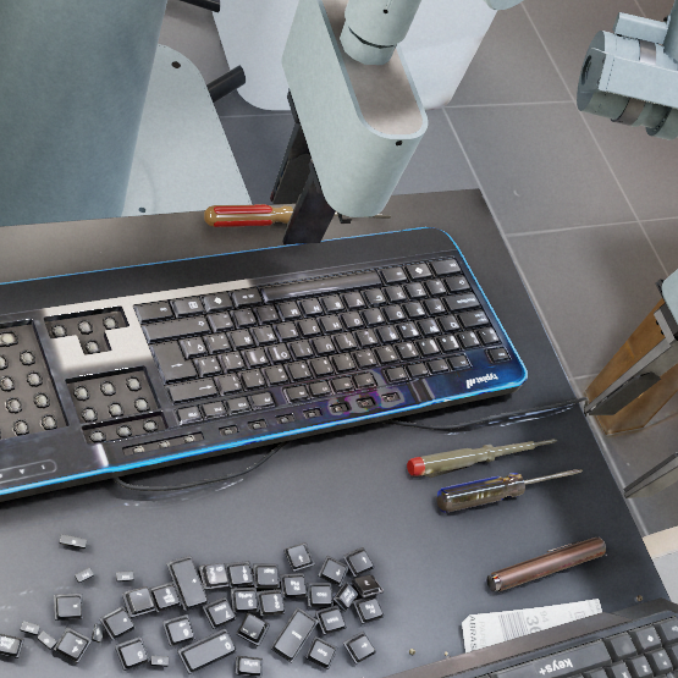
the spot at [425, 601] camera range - 92.1 cm
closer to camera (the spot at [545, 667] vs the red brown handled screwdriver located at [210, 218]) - the spot at [545, 667]
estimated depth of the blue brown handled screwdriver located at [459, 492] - 95.7 cm
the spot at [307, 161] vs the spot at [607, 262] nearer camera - the spot at [307, 161]
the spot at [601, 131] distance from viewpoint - 248.1 cm
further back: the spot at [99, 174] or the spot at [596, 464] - the spot at [99, 174]
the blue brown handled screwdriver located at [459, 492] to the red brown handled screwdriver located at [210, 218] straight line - 29.6 cm
